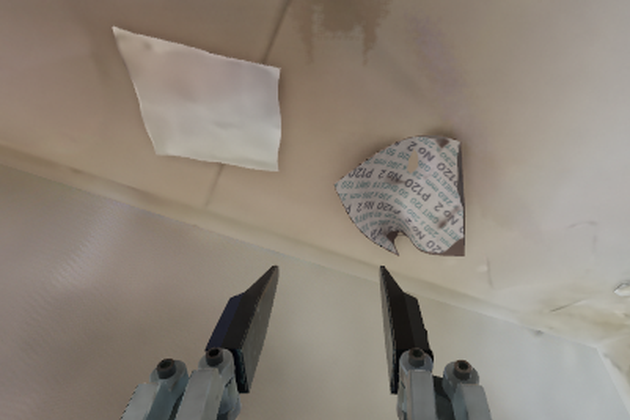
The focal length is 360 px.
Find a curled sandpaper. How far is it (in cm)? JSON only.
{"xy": [388, 198], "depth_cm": 29.2}
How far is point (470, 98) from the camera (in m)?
0.235
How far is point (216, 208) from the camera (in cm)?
30.6
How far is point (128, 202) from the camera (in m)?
0.300
